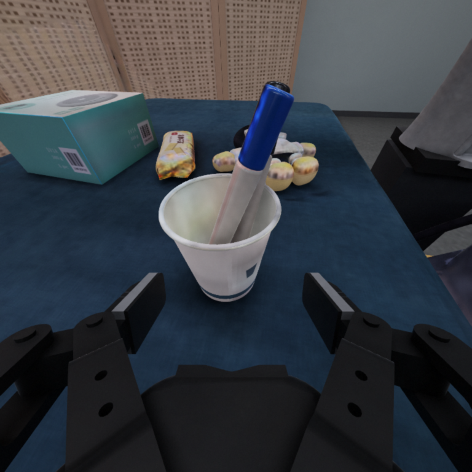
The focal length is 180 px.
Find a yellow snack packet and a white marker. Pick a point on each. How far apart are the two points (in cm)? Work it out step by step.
Yellow snack packet: at (174, 149), depth ≈ 31.4 cm
White marker: at (228, 211), depth ≈ 11.0 cm
Gap in the image plane ≈ 16.7 cm
Depth gap = 31.4 − 11.0 = 20.4 cm
Distance = √(gap in the image plane² + depth gap²) = √(16.7² + 20.4²) = 26.4 cm
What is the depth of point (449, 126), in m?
0.290
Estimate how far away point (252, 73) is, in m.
1.061
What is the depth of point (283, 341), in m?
0.137
